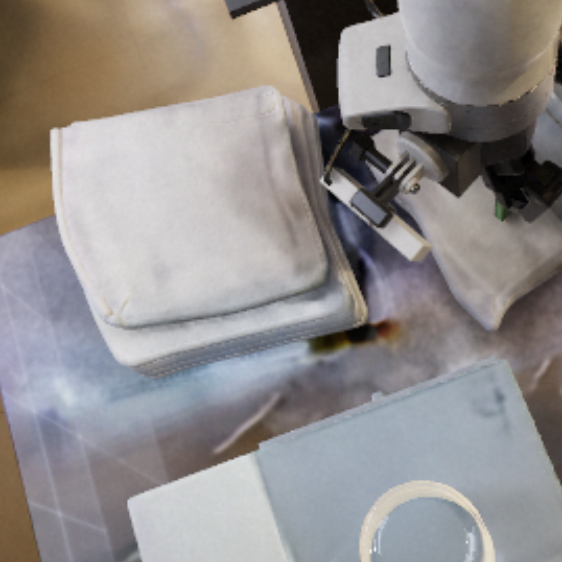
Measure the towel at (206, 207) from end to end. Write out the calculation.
Physical size: about 18.0 cm
Opposite edges: (60, 237), (304, 188)
Size in the image = sqrt((304 - 60)^2 + (237 - 188)^2) = 249 px
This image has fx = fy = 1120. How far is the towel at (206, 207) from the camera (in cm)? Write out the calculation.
Distance from the camera = focal length * physical size / size in the image = 1120 * 18.0 / 249 = 81.0 cm
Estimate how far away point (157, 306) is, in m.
0.80
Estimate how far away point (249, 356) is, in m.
0.86
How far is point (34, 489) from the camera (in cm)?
84.6
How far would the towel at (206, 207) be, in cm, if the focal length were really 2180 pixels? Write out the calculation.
Distance from the camera = focal length * physical size / size in the image = 2180 * 18.0 / 249 = 157.6 cm
